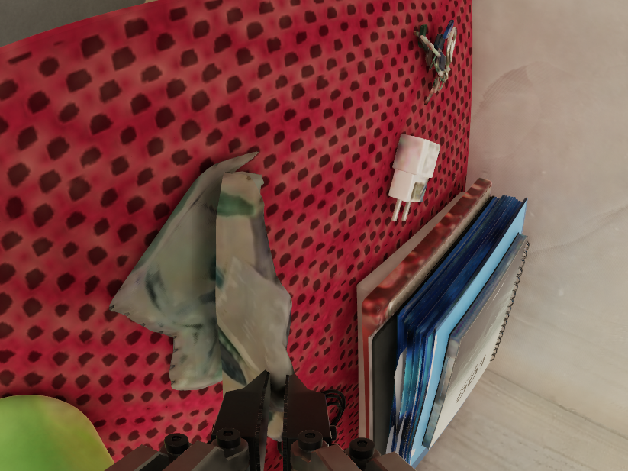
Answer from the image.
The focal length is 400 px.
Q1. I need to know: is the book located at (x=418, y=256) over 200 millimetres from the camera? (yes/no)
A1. yes

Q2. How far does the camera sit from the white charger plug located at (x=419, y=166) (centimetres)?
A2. I'd say 29.7 centimetres.

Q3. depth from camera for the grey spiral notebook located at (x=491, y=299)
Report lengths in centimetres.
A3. Estimated at 35.3 centimetres.

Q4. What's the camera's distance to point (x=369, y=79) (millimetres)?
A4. Its depth is about 255 millimetres.

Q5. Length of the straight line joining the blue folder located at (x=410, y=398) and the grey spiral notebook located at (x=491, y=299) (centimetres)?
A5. 12.0 centimetres

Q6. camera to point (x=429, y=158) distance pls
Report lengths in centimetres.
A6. 30.6 centimetres or so.

